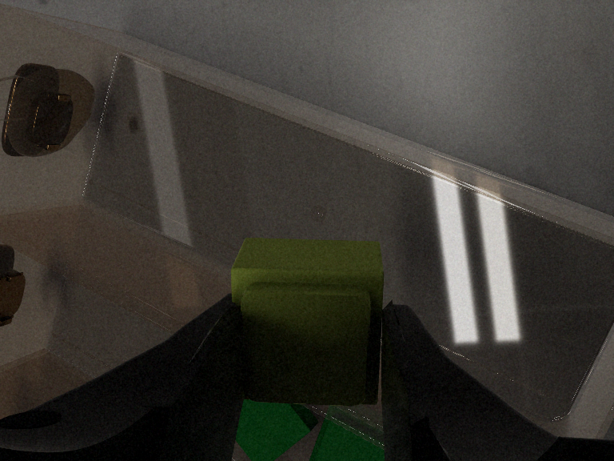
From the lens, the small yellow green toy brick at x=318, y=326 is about 132 millimeters away.
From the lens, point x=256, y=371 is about 136 millimeters away.
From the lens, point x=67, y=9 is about 294 millimeters away.
